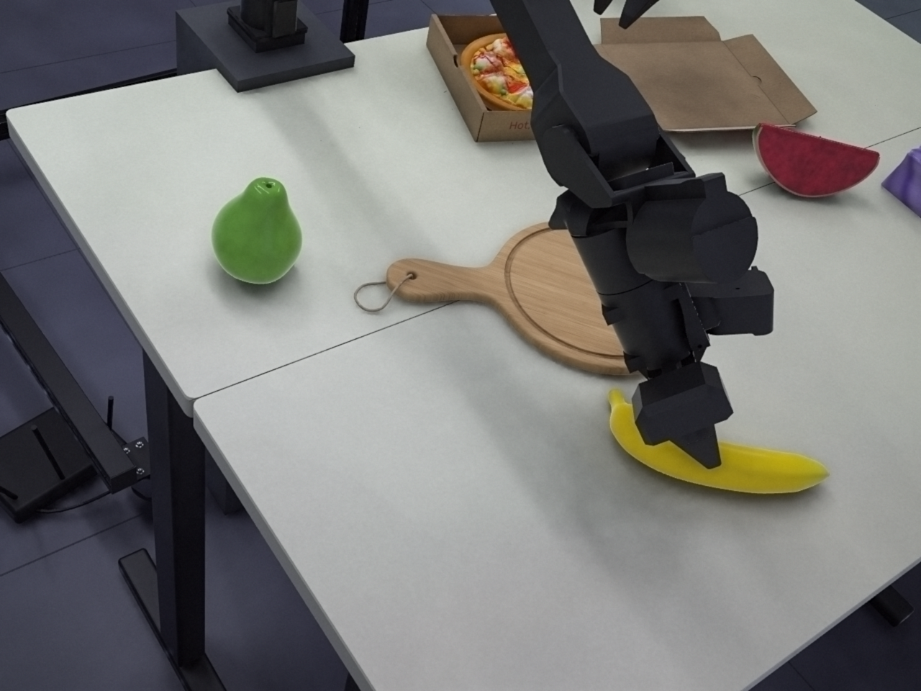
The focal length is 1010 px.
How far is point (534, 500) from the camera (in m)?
0.748
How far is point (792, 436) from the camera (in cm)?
84.2
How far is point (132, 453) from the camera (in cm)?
151.7
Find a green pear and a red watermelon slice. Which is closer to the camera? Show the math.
Green pear: pixel (239, 244), depth ≈ 80.2 cm
Red watermelon slice: pixel (795, 169), depth ≈ 106.4 cm
Depths: 80.2 < 106.4
Closer: green pear
